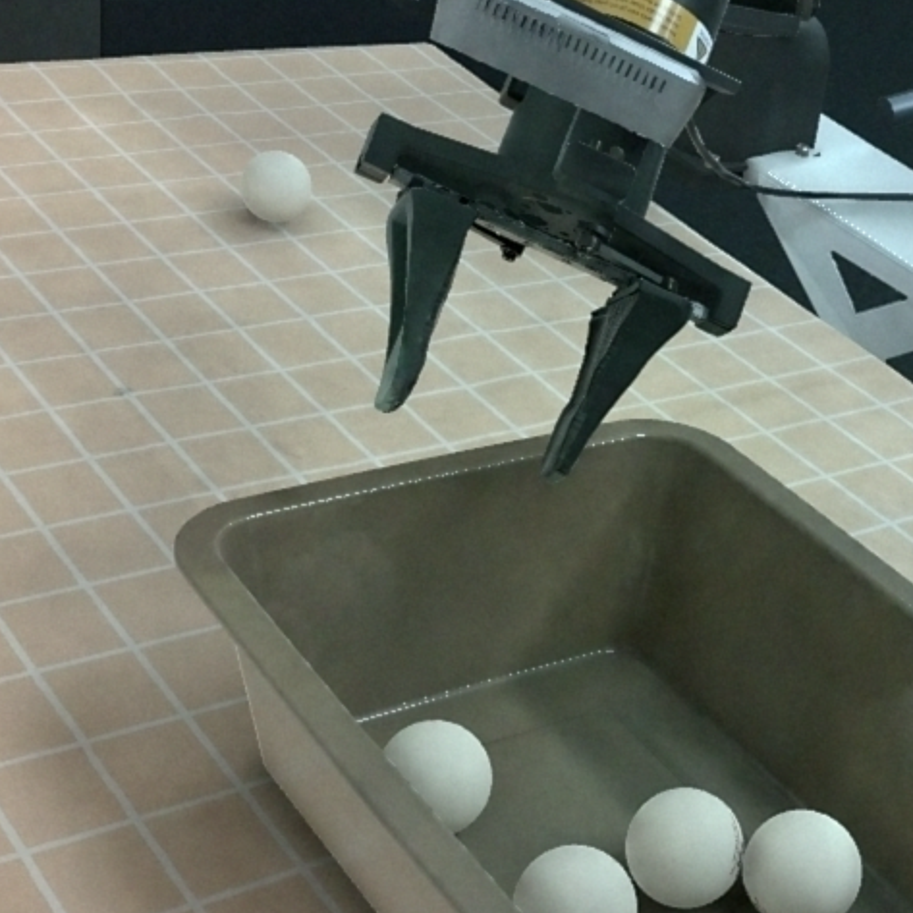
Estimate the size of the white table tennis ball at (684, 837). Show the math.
Physical size ≈ 3.9 cm
Edges: (684, 788), (684, 907)
Size in pixels = 907 − 788 = 119 px
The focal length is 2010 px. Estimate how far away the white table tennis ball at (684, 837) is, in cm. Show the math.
Depth = focal length × physical size ÷ size in pixels = 2010 × 3.9 ÷ 119 = 65.9 cm
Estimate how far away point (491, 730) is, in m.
0.76
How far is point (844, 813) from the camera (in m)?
0.73
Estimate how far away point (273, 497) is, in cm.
71.6
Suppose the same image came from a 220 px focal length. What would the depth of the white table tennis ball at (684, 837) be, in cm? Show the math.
Depth = focal length × physical size ÷ size in pixels = 220 × 3.9 ÷ 119 = 7.2 cm
